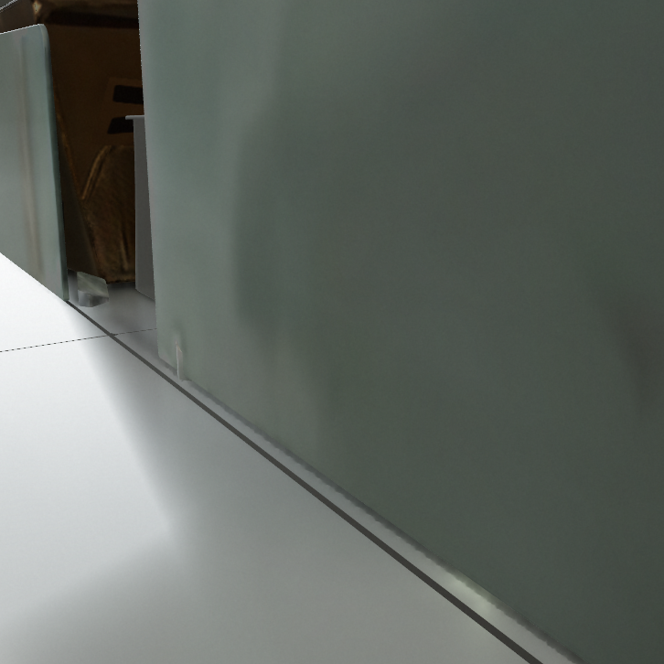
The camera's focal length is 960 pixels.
Depth-wise, the spot at [592, 203] or the spot at [285, 118]: which comes first?
Answer:
the spot at [592, 203]
How far apart, point to point, are the spot at [588, 278] and the spot at [123, 204]? Report lengths in inches. No need to be exact. Write numbers in words.
Answer:
thirty-two inches
How far from the camera would you say the spot at [592, 387] is? Report lengths in inches. No need to be exact. Write numbers in words.
Answer:
thirteen inches
If I'm looking through this camera, how far away is the spot at [588, 278]? Report lengths in inches. No need to be exact. Write numbers in words.
Answer:
thirteen inches
The spot at [432, 633] nearer to the lens than the spot at [123, 204]? Answer yes or no.
Answer:
yes
What distance is the spot at [62, 183] from the camera at? Report lengths in inches. No need to be exact. Write numbers in words.
Answer:
forty-three inches
